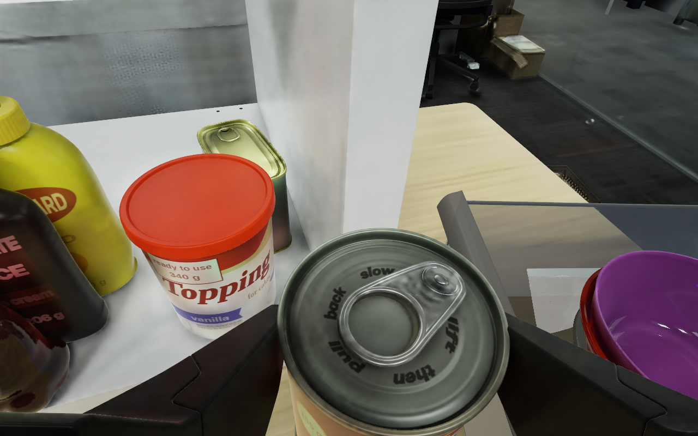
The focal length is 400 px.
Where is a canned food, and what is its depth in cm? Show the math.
Position in the image: (391, 357)
Edge pixels: (277, 331), (508, 331)
Span in pixels = 508 - 277 = 231 px
True span ≈ 5.3 cm
Distance = focal length · true span / span in pixels = 400 · 5.3 / 231 = 9.2 cm
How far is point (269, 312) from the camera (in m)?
0.098
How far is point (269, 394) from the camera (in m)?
0.087
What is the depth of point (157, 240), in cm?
22.1
